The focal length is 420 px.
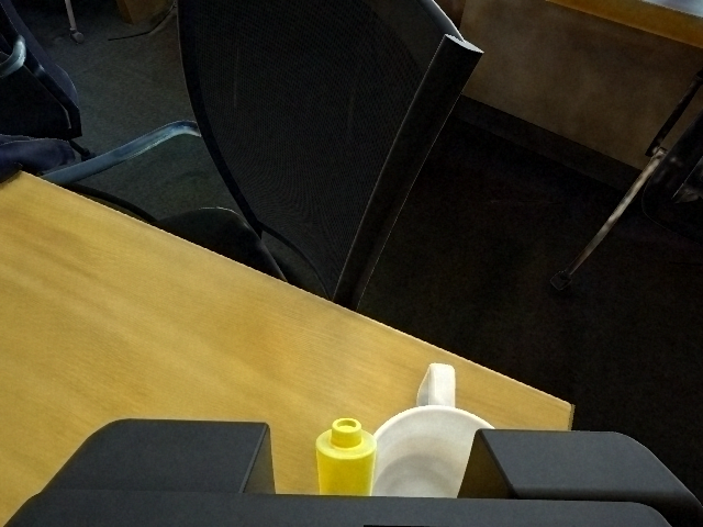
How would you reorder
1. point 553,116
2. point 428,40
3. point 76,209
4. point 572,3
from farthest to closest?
point 553,116 > point 572,3 > point 76,209 > point 428,40

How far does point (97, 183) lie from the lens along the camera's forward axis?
4.895 ft

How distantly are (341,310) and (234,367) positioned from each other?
102mm

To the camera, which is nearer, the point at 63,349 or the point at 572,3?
the point at 63,349

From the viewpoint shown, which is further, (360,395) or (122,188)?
(122,188)

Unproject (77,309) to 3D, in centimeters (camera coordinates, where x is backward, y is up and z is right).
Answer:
(-37.2, -4.1, -24.4)

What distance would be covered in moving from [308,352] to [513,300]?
1033mm

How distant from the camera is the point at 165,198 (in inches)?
57.41

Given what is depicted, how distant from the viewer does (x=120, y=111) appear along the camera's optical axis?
1740 millimetres

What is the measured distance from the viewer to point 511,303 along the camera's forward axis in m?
1.239

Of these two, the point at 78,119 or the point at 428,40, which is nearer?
the point at 428,40

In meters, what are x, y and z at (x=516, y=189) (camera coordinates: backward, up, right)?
(-1.519, 0.269, 0.600)

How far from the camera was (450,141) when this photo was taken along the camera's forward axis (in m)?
1.672

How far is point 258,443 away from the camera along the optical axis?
45mm

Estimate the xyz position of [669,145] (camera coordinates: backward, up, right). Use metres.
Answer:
(-1.344, 0.379, 1.021)

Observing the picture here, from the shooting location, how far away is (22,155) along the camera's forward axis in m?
0.483

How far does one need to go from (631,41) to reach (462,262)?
809 mm

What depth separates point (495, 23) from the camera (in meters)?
1.431

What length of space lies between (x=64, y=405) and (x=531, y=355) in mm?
1097

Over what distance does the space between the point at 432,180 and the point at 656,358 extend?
873 millimetres

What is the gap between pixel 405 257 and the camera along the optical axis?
1.330m

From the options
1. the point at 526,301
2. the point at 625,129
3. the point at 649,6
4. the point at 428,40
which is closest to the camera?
the point at 428,40

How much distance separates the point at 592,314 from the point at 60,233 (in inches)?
50.84
